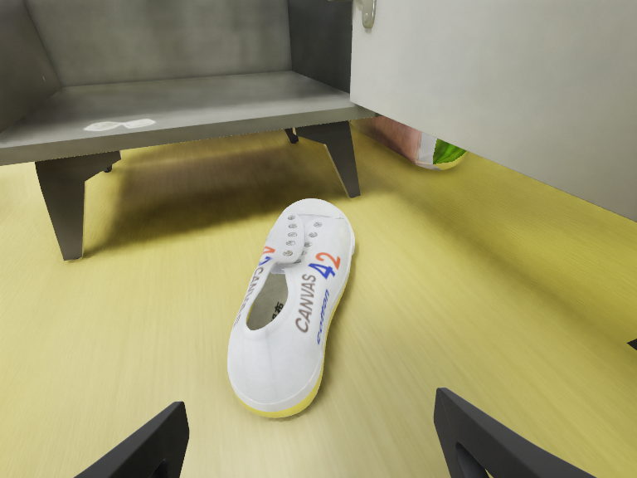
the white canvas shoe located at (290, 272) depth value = 0.257 metres.
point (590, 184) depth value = 0.163 metres.
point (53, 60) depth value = 0.460 metres.
